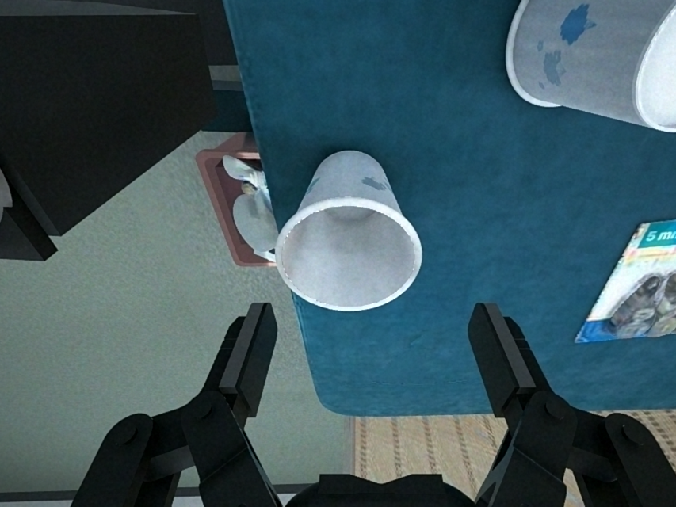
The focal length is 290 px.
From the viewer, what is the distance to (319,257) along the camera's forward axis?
19.0 cm

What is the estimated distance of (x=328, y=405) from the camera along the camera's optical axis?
44.3 cm

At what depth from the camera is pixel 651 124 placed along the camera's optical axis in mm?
99

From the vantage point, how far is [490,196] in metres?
0.214

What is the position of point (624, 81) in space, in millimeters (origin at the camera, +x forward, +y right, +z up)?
(95, 101, 61)

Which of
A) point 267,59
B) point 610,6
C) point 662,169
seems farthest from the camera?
point 662,169

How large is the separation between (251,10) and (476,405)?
522mm

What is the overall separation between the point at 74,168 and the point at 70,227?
0.050m

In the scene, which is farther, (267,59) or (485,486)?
(267,59)

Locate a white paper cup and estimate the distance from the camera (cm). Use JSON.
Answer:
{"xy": [360, 226], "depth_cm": 22.0}

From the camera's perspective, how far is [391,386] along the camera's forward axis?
1.320 ft

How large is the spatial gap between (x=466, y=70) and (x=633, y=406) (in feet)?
1.927

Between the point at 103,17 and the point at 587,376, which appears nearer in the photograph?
the point at 103,17

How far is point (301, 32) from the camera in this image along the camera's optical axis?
0.160 metres

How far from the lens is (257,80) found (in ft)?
0.578

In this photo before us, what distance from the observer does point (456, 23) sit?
15.2cm

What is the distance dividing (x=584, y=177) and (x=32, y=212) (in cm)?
41.4

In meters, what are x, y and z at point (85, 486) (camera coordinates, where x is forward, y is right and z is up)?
(0.077, -0.060, -0.056)
